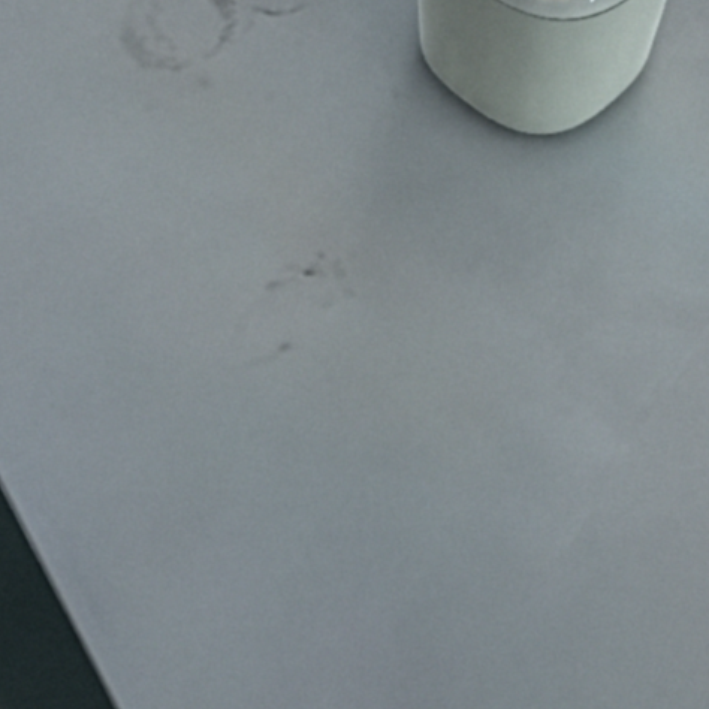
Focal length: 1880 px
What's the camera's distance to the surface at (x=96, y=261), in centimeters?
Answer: 108.8
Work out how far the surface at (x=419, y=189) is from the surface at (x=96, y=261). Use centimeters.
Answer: 19.4
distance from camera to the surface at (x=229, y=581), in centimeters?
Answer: 100.1
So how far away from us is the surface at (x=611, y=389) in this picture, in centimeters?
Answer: 104.9
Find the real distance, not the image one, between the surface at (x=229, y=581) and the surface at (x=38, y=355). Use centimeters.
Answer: 17.4
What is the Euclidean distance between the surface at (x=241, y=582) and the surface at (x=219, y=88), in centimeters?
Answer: 31.6
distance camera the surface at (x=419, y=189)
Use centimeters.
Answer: 110.8
